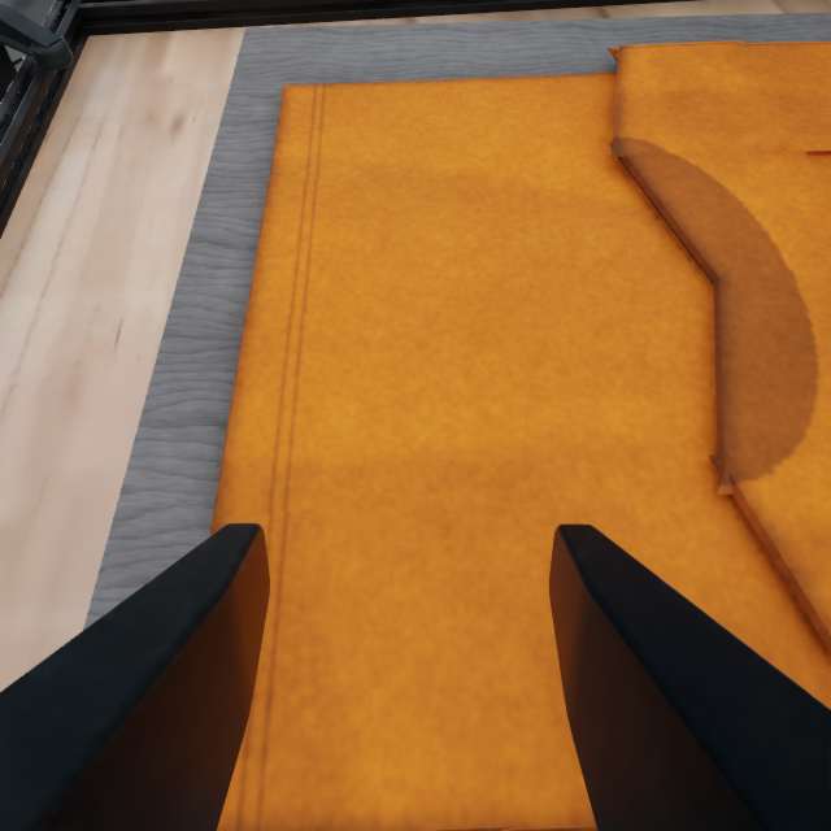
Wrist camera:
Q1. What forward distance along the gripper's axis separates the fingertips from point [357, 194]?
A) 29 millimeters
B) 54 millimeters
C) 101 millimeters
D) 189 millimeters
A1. D) 189 millimeters

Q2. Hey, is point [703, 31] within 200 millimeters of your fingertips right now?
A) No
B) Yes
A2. A) No

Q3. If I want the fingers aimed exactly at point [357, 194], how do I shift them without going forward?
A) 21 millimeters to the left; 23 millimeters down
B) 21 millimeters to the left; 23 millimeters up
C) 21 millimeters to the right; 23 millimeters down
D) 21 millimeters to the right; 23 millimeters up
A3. B) 21 millimeters to the left; 23 millimeters up

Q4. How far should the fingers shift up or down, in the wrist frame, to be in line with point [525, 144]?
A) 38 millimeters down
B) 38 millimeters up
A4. B) 38 millimeters up

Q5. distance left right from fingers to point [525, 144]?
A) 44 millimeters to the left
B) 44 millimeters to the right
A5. B) 44 millimeters to the right

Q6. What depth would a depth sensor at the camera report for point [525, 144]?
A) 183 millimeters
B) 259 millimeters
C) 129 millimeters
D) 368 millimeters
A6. B) 259 millimeters

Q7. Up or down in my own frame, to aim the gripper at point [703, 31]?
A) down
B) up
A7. B) up

